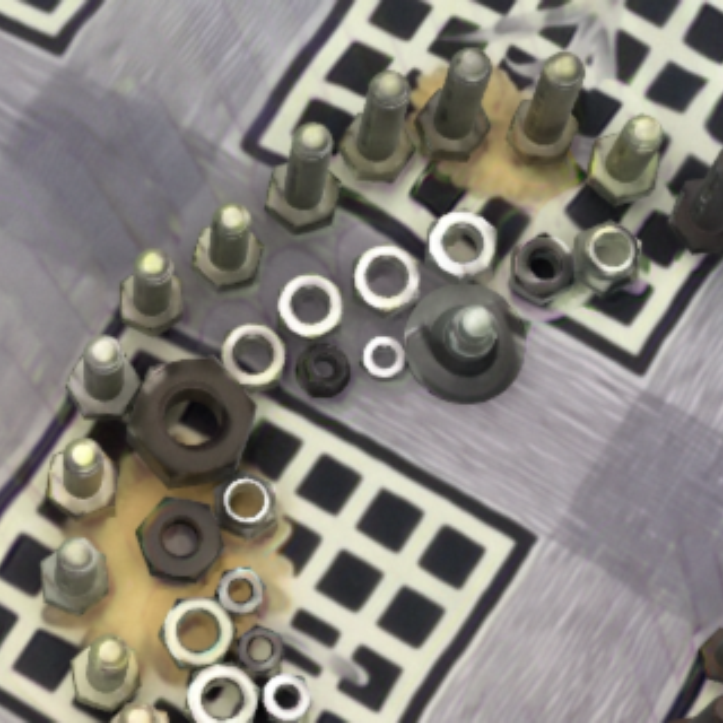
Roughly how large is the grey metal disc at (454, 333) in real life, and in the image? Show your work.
Physical size ≈ 3.4 cm
Opposite edges: (421, 300), (508, 387)
Size in the image = √((508 - 421)² + (387 - 300)²) = 123 px
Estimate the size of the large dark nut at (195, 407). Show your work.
Physical size ≈ 3.9 cm
Opposite edges: (168, 489), (213, 354)
Size in the image = √((213 - 168)² + (489 - 354)²) = 142 px
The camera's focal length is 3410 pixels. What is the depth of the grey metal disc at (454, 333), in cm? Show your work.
Depth = focal length × physical size / size in the image = 3410 × 3.4 / 123 = 94.3 cm
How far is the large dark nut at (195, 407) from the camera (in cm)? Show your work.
Depth = focal length × physical size / size in the image = 3410 × 3.9 / 142 = 93.7 cm
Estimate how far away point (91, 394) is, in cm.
94.3
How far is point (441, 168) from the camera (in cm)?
97.4
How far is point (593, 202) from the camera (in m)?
0.972
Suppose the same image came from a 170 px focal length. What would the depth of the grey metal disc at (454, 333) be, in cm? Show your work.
Depth = focal length × physical size / size in the image = 170 × 3.4 / 123 = 4.7 cm
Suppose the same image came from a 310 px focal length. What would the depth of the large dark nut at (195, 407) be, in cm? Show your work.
Depth = focal length × physical size / size in the image = 310 × 3.9 / 142 = 8.5 cm
